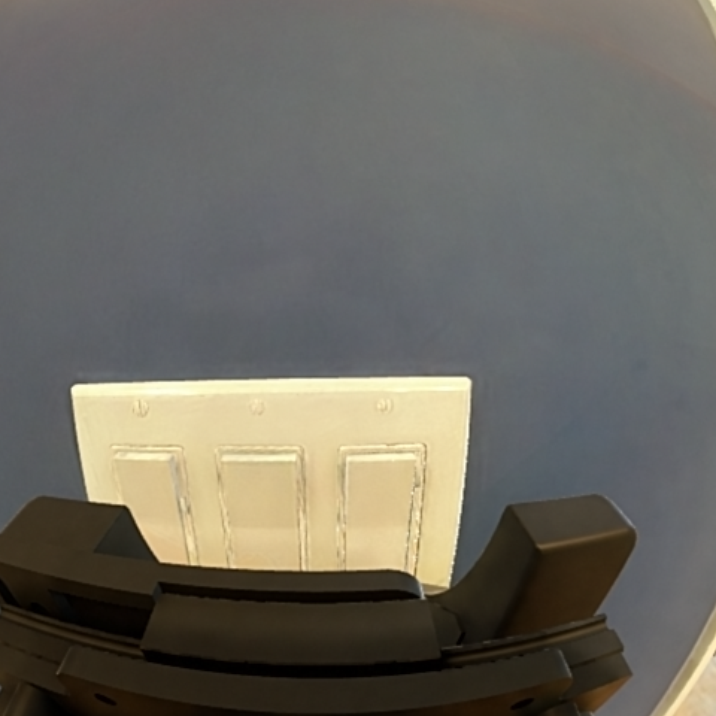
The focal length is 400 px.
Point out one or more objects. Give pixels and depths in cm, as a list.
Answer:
- light switch panel (376,409): 14.2 cm
- light switch rocker (382,540): 14.5 cm

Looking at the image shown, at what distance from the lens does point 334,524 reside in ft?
0.474

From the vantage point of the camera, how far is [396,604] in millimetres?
35

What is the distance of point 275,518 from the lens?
0.140m

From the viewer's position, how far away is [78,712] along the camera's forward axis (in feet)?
0.075

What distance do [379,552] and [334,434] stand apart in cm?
5.3

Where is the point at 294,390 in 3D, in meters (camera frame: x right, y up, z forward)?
(-0.023, -0.011, 0.139)

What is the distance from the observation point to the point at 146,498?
13.3cm

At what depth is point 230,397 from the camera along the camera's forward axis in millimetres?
137

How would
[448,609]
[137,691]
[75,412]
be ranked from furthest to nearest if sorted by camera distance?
[75,412] → [448,609] → [137,691]

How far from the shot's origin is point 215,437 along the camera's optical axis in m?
0.137

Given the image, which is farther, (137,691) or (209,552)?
(209,552)

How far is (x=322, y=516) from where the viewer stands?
14.4 centimetres

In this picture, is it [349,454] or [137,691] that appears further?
[349,454]

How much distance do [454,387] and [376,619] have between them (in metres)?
0.118

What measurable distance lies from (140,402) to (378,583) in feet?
0.421

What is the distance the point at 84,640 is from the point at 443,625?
66 mm

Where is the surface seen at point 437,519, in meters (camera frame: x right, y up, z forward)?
(0.033, -0.064, 0.149)
